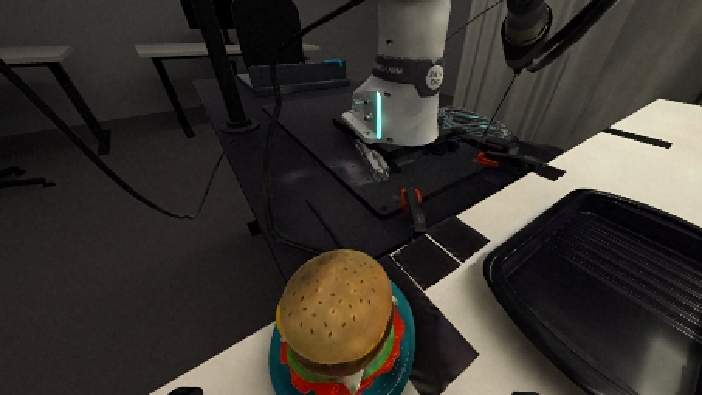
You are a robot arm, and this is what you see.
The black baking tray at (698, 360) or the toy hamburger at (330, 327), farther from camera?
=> the black baking tray
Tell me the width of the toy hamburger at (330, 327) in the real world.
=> about 66 millimeters
